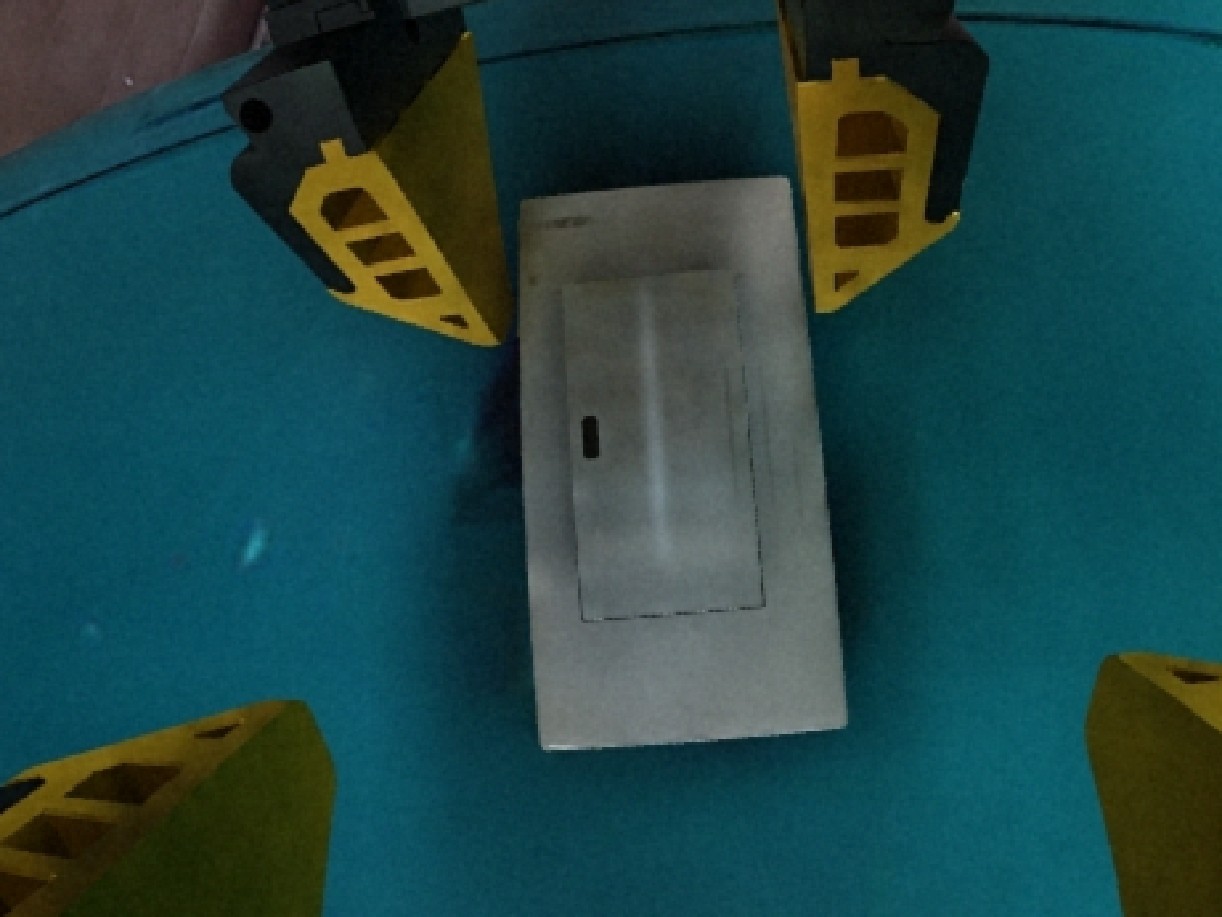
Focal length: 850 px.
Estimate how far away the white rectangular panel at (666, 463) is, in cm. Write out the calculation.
Actual span ≈ 5.9 cm
Endpoints: (522, 476), (821, 451)
Span in pixels = √((821 − 522)² + (476 − 451)²) = 300 px
Distance from the camera = focal length × actual span / span in pixels = 850 × 5.9 / 300 = 16.7 cm
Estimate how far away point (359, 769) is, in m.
0.188
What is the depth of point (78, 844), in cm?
6.0
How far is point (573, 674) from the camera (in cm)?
15.8
